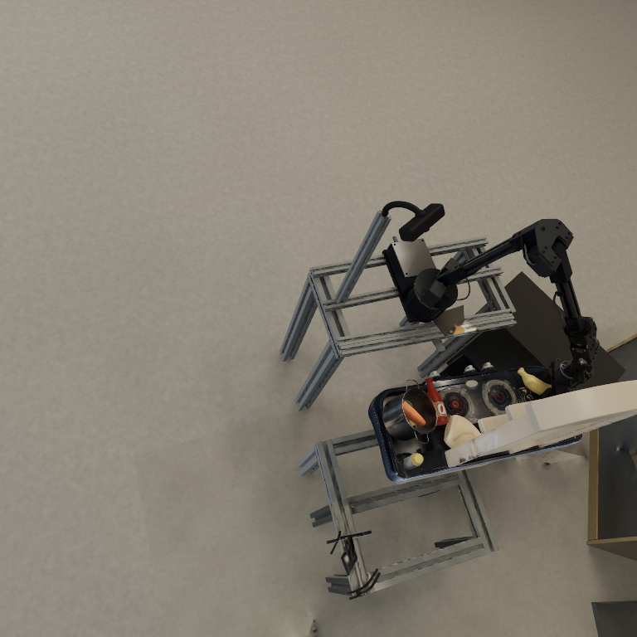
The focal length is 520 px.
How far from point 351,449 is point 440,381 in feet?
0.993

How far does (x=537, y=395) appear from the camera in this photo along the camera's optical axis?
1.174m

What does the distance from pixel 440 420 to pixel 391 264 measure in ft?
1.254

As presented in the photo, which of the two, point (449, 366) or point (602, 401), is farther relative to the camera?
point (449, 366)

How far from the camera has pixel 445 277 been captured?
1.083 m

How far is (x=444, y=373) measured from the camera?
4.384 ft

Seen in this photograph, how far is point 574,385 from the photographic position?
41.30 inches

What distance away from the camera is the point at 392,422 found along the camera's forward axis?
104.0cm

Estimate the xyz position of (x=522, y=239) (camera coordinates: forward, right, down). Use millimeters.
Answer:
(890, 349, -136)

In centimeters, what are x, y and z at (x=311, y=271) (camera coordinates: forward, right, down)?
(119.7, -1.6, -10.8)

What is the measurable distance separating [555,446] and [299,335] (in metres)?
0.724

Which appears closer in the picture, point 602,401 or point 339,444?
point 602,401

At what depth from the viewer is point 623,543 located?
4.858 feet

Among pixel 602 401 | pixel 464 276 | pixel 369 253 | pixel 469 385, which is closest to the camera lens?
pixel 602 401

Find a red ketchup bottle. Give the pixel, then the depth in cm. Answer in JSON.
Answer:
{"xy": [429, 382], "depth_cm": 110.7}

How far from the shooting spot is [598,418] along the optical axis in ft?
2.562

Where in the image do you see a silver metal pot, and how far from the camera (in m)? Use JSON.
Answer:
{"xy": [394, 427], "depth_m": 1.040}

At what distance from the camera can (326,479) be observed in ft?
4.082

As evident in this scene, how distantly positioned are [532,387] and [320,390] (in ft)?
1.806
